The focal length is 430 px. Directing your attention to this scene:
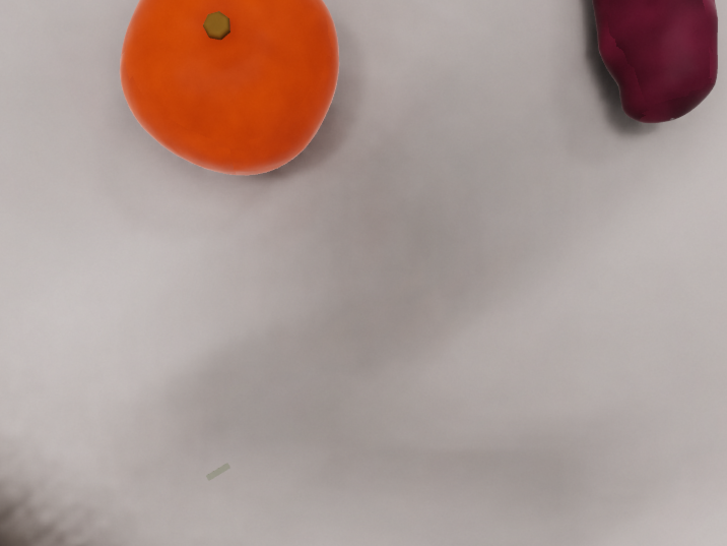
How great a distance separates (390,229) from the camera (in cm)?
18.3

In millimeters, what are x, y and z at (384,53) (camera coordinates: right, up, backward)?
(6, 95, -176)

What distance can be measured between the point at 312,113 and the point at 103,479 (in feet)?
0.544

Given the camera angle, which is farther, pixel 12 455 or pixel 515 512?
pixel 515 512

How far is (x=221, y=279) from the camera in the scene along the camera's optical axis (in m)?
0.170

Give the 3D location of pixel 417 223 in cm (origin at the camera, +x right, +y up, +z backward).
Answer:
(1.9, 2.3, -18.5)

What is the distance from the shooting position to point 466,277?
0.626 ft

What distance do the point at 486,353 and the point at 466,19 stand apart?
0.461 feet

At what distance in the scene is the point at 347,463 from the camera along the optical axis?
0.612 ft

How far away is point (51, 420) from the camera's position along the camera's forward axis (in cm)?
16.0

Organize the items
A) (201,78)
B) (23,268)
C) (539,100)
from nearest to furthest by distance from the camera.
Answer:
(201,78) → (23,268) → (539,100)

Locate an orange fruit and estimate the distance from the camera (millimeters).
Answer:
(210,18), 109 millimeters

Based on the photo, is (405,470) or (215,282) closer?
(215,282)

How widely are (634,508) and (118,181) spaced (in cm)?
24.9

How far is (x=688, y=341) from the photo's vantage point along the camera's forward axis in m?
0.212

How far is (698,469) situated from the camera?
216 millimetres

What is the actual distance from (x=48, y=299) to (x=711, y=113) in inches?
11.38

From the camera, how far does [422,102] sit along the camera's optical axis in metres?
0.181
